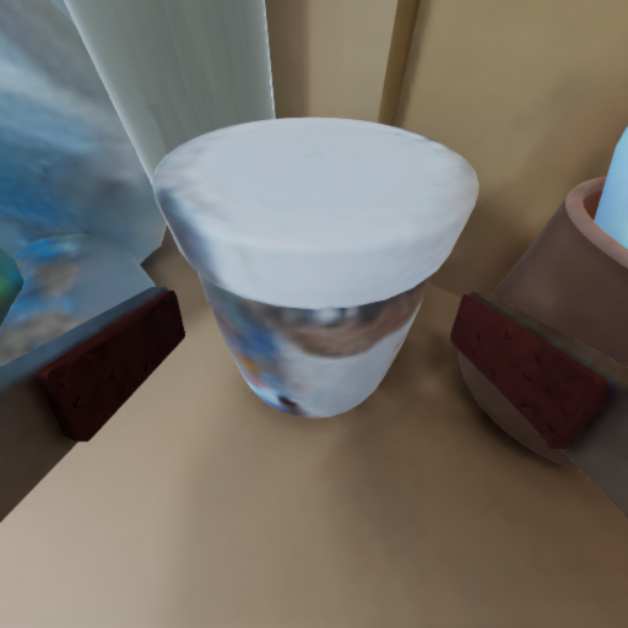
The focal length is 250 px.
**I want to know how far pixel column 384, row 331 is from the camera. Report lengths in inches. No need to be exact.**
3 in.

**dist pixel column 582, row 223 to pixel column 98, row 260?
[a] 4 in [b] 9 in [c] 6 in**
b

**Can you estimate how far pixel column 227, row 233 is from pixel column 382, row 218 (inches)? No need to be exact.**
1 in.

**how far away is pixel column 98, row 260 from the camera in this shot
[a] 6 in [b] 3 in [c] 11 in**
a

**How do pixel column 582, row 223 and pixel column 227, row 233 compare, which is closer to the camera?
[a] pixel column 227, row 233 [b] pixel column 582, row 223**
a

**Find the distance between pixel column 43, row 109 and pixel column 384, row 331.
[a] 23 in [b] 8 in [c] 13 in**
b

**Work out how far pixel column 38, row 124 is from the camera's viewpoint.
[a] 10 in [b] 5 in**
b

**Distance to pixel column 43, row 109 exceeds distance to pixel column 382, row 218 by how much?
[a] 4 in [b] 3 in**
b

